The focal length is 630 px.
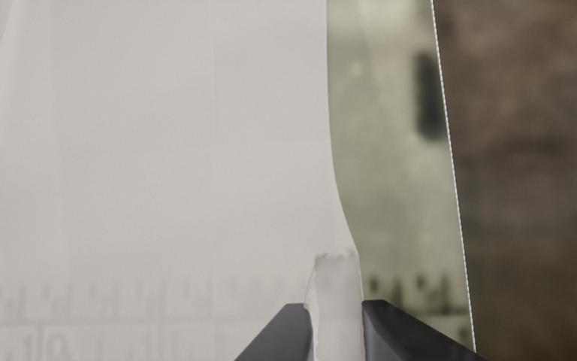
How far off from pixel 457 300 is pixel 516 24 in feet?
0.213

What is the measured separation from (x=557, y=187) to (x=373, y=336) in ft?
0.221

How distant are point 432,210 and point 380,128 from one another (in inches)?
0.85

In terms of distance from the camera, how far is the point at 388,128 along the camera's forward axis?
14.1cm

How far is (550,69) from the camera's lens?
5.63 inches

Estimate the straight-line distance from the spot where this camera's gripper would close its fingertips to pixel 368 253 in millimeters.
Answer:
29

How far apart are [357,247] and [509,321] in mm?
35

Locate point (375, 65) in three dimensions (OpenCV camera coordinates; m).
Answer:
(0.020, -0.026, 0.143)

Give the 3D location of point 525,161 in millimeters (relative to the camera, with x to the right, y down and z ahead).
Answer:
(53, -4, 139)

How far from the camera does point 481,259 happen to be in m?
0.135

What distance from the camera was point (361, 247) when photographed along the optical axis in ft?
0.446

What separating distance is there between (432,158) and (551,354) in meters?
0.048

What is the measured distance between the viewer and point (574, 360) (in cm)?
13.1

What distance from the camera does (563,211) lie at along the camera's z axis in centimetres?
13.7

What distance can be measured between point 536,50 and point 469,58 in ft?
0.051

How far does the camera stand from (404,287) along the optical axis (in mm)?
134

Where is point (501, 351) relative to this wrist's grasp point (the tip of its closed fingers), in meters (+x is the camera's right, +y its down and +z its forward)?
(0.038, 0.009, 0.021)

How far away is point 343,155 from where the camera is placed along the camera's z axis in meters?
0.140

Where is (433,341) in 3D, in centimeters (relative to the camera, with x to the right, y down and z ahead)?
(2.0, 2.2, 8.6)

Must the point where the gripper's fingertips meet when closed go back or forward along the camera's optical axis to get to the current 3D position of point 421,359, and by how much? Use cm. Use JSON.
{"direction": "back", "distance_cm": 3.1}

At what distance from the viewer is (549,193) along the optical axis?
0.452ft
